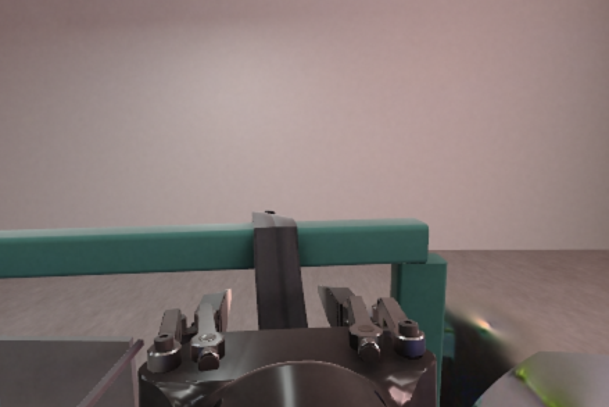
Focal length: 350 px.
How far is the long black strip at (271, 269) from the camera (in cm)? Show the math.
True size ≈ 3.1 cm
Edges: (255, 271), (301, 268)
Apparent size = √((301 − 255)² + (271 − 268)²) = 46 px
Depth = focal length × true size / apparent size = 350 × 3.1 / 46 = 23.6 cm
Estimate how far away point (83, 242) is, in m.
0.24
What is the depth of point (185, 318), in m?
0.15
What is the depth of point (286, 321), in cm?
22.0
